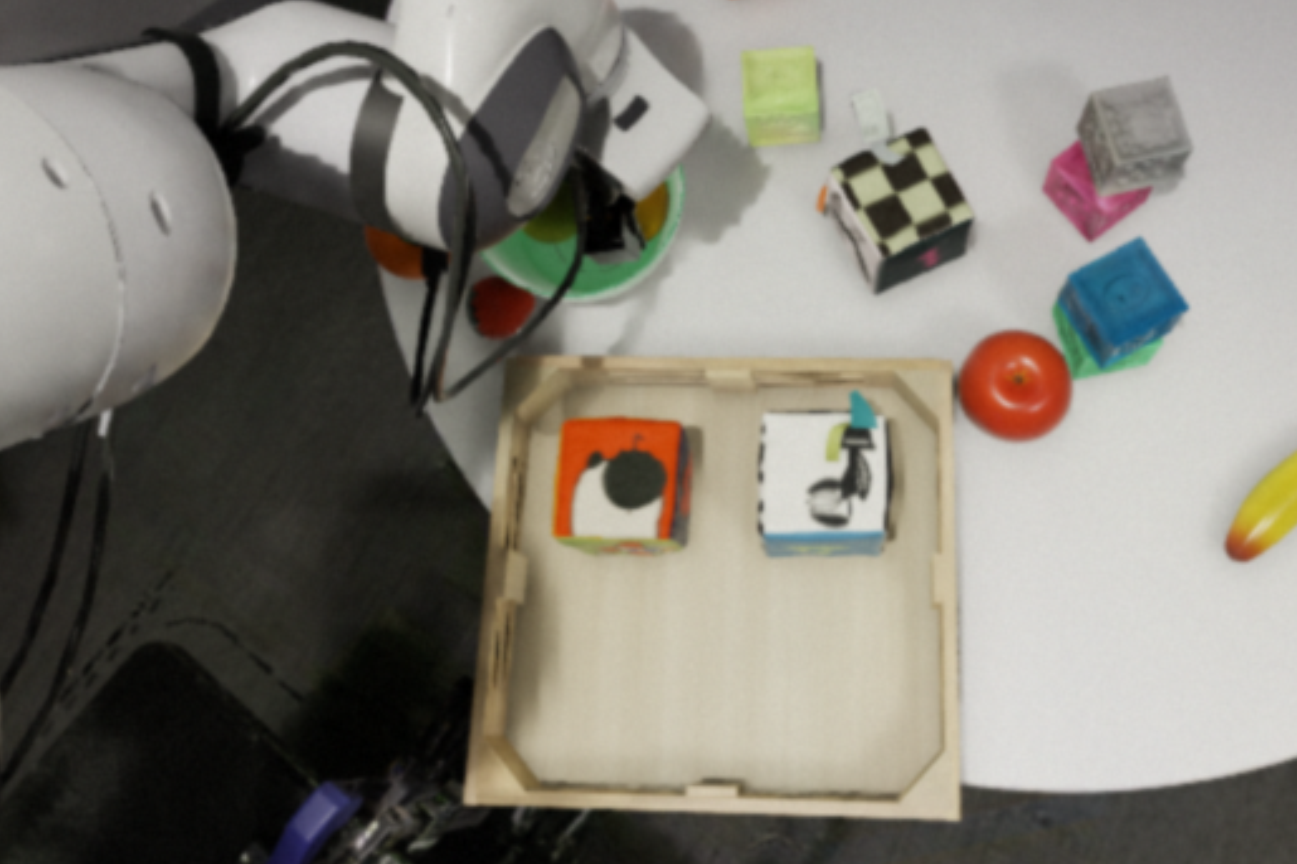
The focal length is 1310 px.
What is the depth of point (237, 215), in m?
1.811
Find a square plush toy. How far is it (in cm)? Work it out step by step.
Location: (827, 489)
Edge pixels: (823, 410), (827, 556)
Size in pixels = √((827 - 823)² + (556 - 410)²) = 146 px
Actual size ≈ 9.4 cm
Distance = focal length · actual size / size in pixels = 1310 · 9.4 / 146 = 84.3 cm
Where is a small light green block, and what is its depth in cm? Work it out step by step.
Location: (789, 114)
Edge pixels: (776, 47), (783, 143)
Size in pixels = √((783 - 776)² + (143 - 47)²) = 96 px
Actual size ≈ 7.2 cm
Distance = focal length · actual size / size in pixels = 1310 · 7.2 / 96 = 98.2 cm
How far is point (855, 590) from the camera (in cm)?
86.8
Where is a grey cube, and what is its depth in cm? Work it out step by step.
Location: (1124, 122)
Edge pixels: (1083, 152), (1183, 120)
Size in pixels = √((1183 - 1083)² + (152 - 120)²) = 105 px
Actual size ≈ 7.4 cm
Distance = focal length · actual size / size in pixels = 1310 · 7.4 / 105 = 92.3 cm
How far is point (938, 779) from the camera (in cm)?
78.0
